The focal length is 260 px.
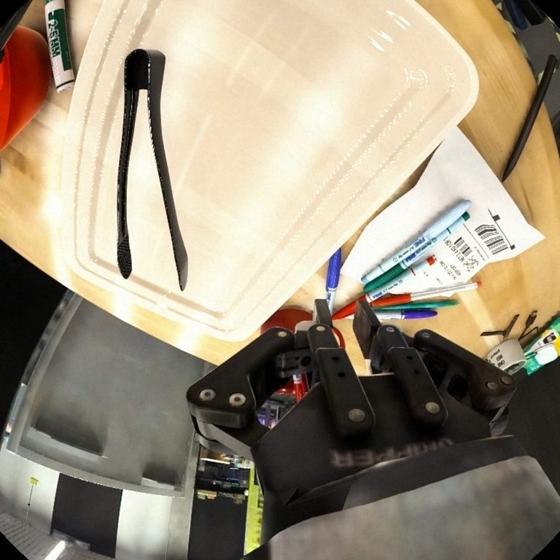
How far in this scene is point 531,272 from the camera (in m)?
0.249

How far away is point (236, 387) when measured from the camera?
0.080 metres

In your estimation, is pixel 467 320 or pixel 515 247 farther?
pixel 467 320

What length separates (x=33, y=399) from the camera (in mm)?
596

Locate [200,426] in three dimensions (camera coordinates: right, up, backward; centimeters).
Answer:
(-2.8, -5.1, -7.7)

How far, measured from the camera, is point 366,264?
0.848 ft

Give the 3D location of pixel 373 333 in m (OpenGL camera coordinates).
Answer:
(0.049, -0.028, -0.128)

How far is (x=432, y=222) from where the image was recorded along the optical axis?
21.7 centimetres

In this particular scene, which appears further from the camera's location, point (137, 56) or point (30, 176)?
point (30, 176)

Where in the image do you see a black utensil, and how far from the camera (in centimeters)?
(150, 63), 10.8 centimeters

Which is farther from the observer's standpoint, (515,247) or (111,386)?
(111,386)

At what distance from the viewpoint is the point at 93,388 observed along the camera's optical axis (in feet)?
3.011

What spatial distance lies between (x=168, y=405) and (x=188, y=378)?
0.988 feet

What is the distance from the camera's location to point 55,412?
0.681 metres

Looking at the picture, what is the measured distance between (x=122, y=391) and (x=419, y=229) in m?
1.429

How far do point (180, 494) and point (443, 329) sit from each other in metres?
1.789

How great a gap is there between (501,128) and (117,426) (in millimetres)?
1568

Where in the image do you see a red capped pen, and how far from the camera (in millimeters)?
[473, 284], 260 millimeters

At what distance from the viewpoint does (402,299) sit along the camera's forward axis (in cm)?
28.3

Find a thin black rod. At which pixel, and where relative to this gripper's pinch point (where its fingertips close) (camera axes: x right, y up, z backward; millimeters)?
(512,158), offset (174, 132, 16)

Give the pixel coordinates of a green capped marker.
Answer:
(64, 79)
